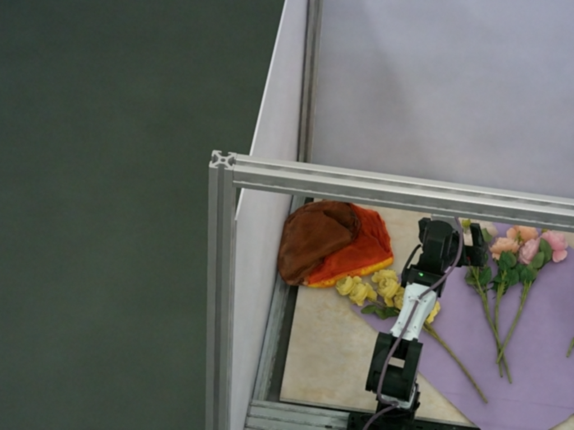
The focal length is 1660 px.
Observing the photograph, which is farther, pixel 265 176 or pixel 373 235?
pixel 373 235

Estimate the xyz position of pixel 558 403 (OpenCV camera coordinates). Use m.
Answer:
(0.603, 0.420, 3.672)

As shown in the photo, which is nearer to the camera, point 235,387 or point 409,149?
point 235,387

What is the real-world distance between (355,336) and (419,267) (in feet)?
1.302

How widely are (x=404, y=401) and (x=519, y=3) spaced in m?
0.991

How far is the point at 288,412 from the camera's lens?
362.8 centimetres

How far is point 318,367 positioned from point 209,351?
0.720 m

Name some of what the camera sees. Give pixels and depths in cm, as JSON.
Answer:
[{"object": "yellow flowers", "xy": [357, 289], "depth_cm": 382.6}, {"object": "peach peony spray", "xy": [504, 249], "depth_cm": 392.6}, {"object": "white peony spray", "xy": [480, 277], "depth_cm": 388.5}, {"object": "pink flowers", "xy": [537, 254], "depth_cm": 390.3}]

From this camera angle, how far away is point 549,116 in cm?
392.5

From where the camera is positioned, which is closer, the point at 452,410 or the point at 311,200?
the point at 452,410

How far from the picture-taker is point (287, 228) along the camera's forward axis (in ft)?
13.028

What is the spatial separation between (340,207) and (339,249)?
0.416 ft

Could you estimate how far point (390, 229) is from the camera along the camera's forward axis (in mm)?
4017

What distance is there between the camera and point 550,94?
12.720 ft

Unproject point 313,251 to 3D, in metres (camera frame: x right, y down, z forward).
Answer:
(0.062, 0.086, 3.876)

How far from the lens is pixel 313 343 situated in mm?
3763

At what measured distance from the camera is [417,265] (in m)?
3.442

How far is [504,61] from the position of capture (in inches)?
150.58
